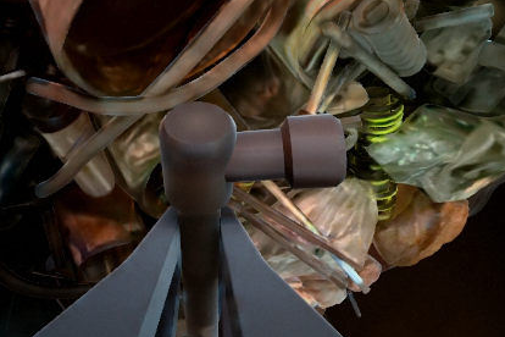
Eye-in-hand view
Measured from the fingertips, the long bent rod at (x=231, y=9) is twenty-six centimetres away.
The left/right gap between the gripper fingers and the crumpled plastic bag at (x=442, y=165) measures twenty-five centimetres to the right.
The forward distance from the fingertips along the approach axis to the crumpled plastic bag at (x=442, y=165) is twenty-eight centimetres.
